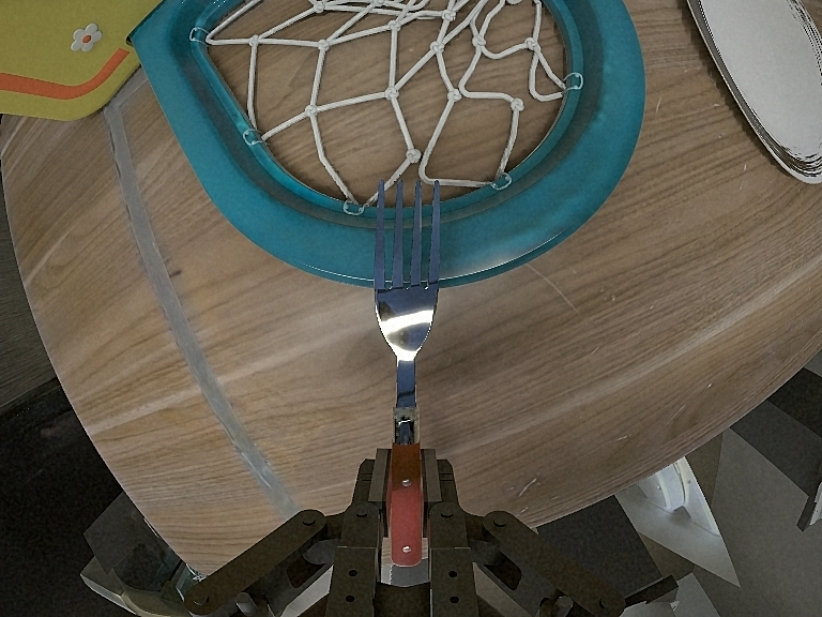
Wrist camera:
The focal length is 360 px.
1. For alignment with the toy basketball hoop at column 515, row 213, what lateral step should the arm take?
5.1 cm to the right
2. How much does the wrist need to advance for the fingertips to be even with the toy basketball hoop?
3.7 cm
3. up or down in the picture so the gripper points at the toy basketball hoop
up
